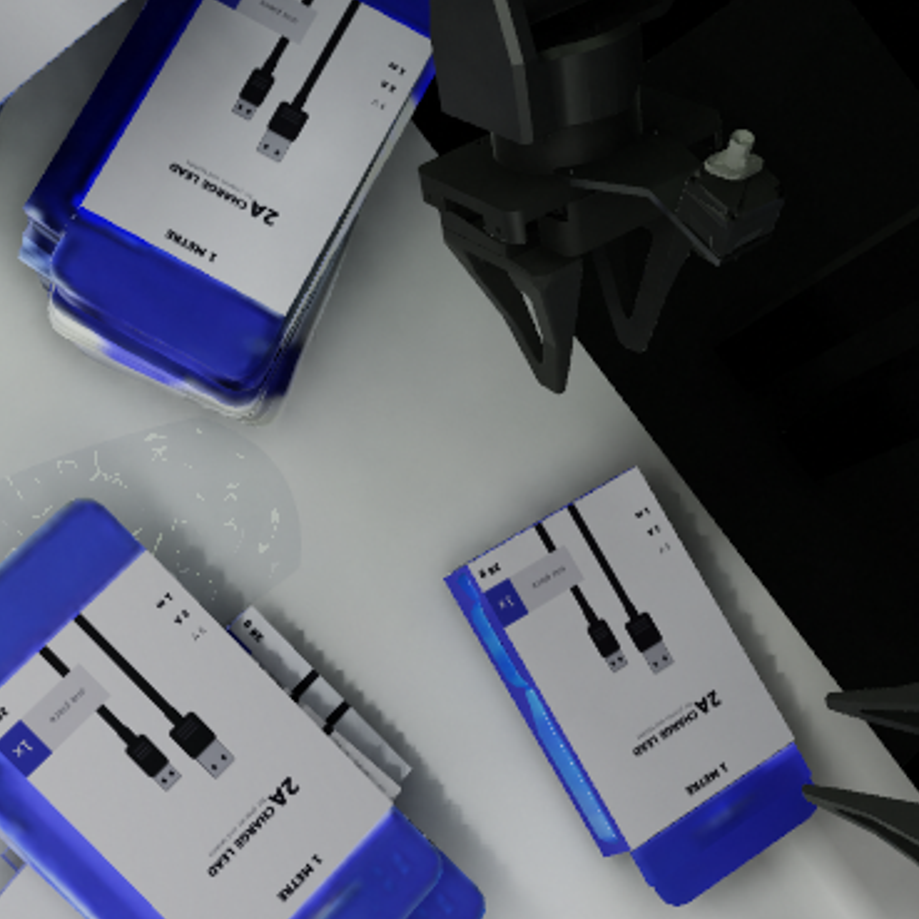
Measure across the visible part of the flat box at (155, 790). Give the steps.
Real size ≈ 12.3 cm
Opposite edges: (57, 887), (271, 678)
Size in pixels = √((271 - 57)² + (887 - 678)²) = 299 px
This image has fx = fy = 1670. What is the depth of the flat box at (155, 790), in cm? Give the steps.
Depth = focal length × real size / size in pixels = 1670 × 12.3 / 299 = 68.7 cm
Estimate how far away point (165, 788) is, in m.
0.687
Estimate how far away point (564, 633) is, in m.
0.773
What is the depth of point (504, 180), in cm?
62.6
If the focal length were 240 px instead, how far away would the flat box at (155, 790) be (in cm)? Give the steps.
Depth = focal length × real size / size in pixels = 240 × 12.3 / 299 = 9.9 cm
